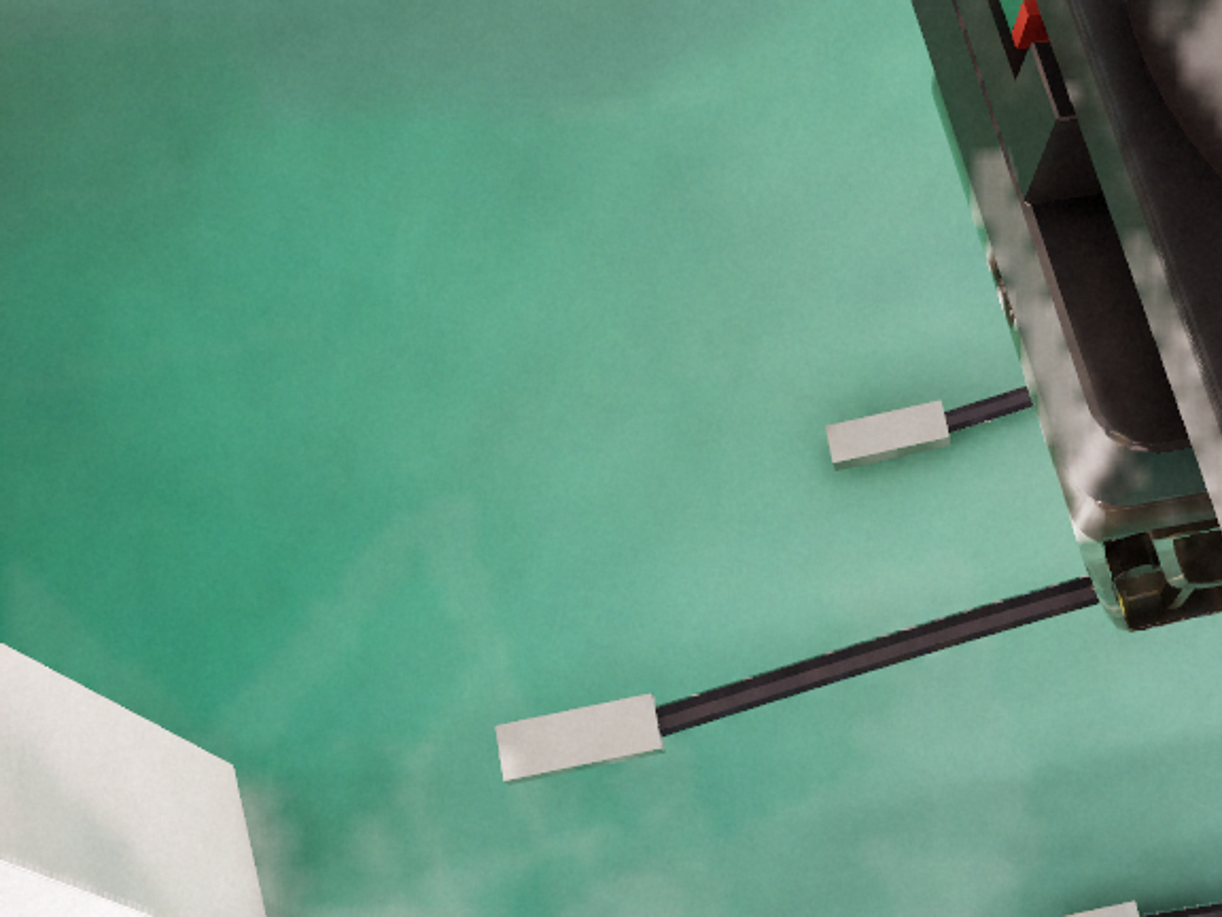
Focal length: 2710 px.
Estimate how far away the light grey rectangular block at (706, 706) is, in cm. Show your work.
Actual size ≈ 5.6 cm
Edges: (500, 759), (1032, 623)
Apparent size = √((1032 − 500)² + (759 − 623)²) = 549 px
Depth = focal length × actual size ÷ apparent size = 2710 × 5.6 ÷ 549 = 27.6 cm
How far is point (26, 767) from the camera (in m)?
0.282
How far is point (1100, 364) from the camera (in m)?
0.193
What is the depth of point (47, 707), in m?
0.295
